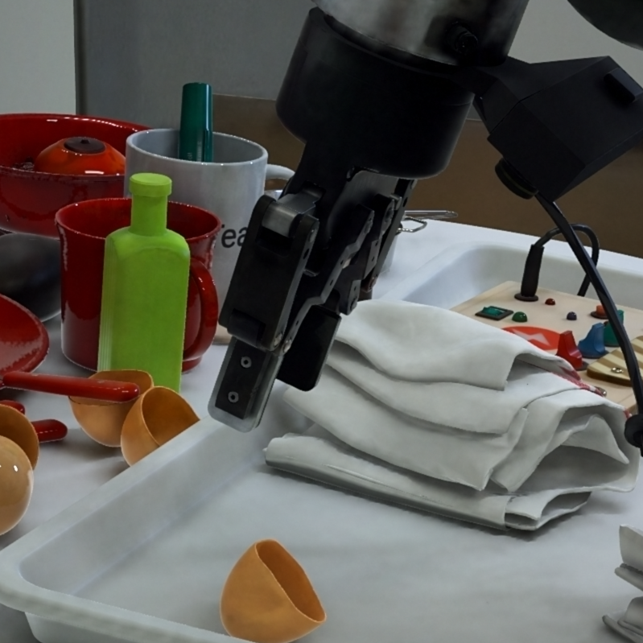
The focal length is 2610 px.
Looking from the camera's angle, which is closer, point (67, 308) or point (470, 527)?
point (470, 527)

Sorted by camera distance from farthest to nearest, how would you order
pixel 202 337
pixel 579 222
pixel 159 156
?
pixel 579 222 → pixel 159 156 → pixel 202 337

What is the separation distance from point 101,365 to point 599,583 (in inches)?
13.00

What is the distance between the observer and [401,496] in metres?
1.260

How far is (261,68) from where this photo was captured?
2182 mm

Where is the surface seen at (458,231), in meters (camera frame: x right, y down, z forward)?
(0.093, -0.061, 1.780)

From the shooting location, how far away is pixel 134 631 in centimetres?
104.2

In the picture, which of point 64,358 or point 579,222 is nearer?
point 64,358

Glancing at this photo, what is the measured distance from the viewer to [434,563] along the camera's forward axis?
1199 millimetres

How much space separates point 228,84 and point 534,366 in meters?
0.923

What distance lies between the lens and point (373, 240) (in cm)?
108.6

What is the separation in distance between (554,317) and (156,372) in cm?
24.6

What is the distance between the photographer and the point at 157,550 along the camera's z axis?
118.5cm

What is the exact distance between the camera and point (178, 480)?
122.9 centimetres

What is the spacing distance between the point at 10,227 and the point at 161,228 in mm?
304

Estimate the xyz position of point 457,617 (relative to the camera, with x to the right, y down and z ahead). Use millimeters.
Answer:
(60, 130, 1143)

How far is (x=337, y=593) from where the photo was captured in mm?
1156
